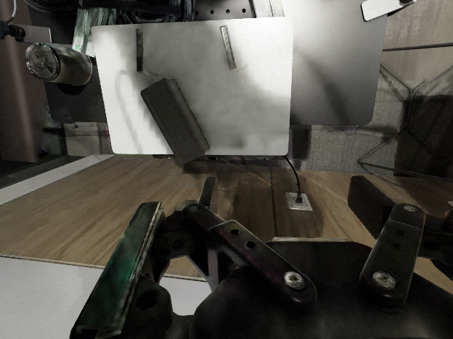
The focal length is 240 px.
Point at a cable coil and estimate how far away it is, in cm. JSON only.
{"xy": [49, 11], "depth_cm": 41.3}
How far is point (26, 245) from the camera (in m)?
0.62
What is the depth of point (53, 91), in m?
0.46
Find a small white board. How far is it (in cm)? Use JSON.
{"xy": [249, 116], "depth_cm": 37.7}
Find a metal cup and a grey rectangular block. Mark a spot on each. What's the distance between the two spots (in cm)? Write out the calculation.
Metal cup: pixel (73, 69), depth ≈ 39.8 cm
Grey rectangular block: pixel (179, 118), depth ≈ 36.1 cm
Offset across the image ≈ 20.4 cm
Depth offset = 39.8 - 36.1 = 3.7 cm
Total distance = sqrt(offset across the image^2 + depth offset^2) = sqrt(20.4^2 + 3.7^2) = 20.7 cm
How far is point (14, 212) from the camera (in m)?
0.78
